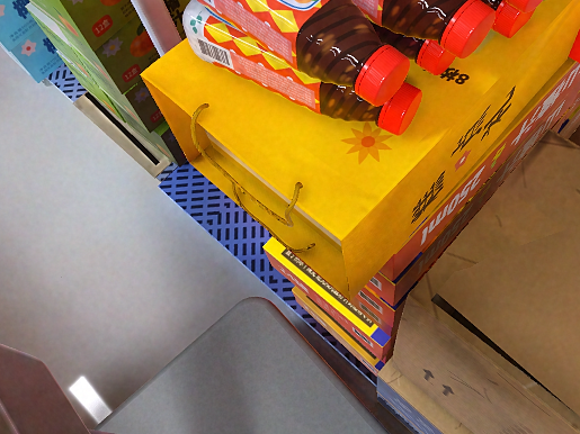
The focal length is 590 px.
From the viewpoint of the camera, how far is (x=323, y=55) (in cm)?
39.5

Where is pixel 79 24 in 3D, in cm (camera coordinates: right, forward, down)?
(-41.7, 115.2, -38.3)

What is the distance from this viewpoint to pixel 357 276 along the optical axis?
52.7 centimetres

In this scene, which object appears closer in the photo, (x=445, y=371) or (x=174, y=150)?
(x=445, y=371)

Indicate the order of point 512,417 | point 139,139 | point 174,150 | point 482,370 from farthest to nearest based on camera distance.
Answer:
point 139,139 > point 174,150 > point 512,417 > point 482,370

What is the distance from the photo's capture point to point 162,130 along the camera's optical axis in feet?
5.086

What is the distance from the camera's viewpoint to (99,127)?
1802 millimetres

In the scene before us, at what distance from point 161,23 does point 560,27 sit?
0.719 m

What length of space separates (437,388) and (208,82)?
580 mm

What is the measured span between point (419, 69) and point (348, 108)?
0.090 metres

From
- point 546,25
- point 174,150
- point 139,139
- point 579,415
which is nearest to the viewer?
point 546,25

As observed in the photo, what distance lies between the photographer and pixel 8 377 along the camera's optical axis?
39.8 centimetres

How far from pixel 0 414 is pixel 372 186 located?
28.4cm

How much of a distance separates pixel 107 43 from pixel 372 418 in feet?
3.135

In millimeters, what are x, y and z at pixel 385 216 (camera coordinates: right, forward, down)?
(77, 474, -1)

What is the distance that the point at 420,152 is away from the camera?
451 mm

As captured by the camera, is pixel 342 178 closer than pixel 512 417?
Yes

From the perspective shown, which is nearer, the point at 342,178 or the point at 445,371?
the point at 342,178

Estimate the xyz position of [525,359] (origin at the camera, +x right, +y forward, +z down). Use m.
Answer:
(0.233, 0.586, 0.141)

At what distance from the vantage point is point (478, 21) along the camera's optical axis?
0.395m

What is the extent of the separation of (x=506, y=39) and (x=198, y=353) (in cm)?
95.4

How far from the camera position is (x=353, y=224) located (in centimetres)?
43.4

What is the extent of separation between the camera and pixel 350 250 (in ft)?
1.514
